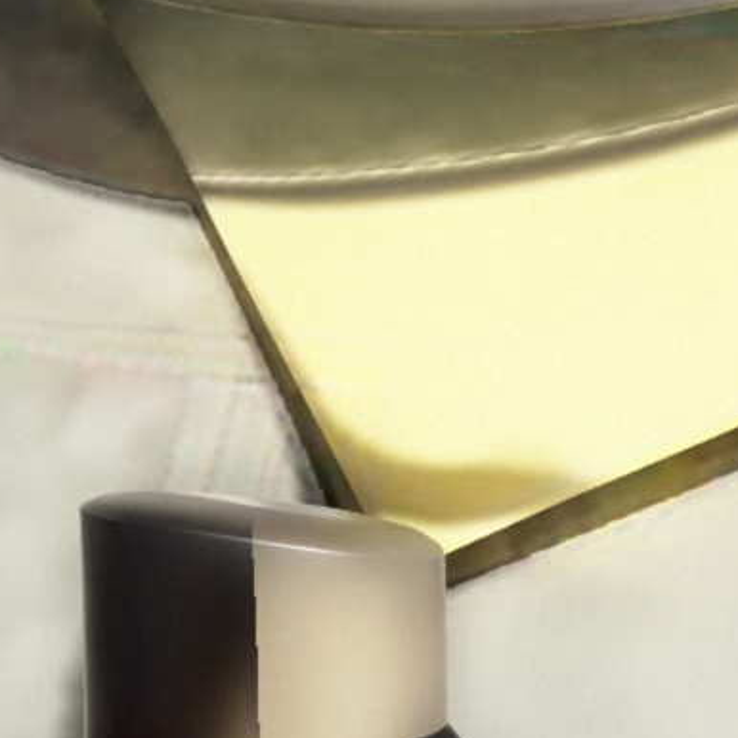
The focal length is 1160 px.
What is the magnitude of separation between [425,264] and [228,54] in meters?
0.03

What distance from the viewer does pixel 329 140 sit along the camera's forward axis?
0.12 meters

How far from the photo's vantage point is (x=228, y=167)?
12.0 cm

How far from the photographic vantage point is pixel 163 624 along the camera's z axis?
9.3cm

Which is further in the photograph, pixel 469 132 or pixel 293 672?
pixel 469 132

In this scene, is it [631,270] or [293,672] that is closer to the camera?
[293,672]

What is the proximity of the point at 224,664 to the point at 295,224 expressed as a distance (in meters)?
0.05

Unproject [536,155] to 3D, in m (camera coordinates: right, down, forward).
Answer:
(0.016, -0.021, 0.117)

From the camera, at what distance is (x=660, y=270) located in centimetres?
11.5

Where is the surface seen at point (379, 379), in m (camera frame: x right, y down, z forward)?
(0.001, 0.001, 0.116)

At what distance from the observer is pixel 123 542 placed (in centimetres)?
9.5

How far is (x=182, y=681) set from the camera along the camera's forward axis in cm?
9.3

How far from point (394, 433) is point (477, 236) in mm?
21

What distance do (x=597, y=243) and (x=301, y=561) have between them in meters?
0.04

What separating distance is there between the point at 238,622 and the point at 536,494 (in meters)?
0.03

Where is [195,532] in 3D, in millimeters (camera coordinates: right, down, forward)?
(-14, 13, 93)

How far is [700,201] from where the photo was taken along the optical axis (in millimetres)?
115

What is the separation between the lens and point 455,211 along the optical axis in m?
0.12

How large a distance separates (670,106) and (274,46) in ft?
0.13

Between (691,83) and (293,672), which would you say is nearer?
(293,672)

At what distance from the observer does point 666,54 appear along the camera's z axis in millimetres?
118
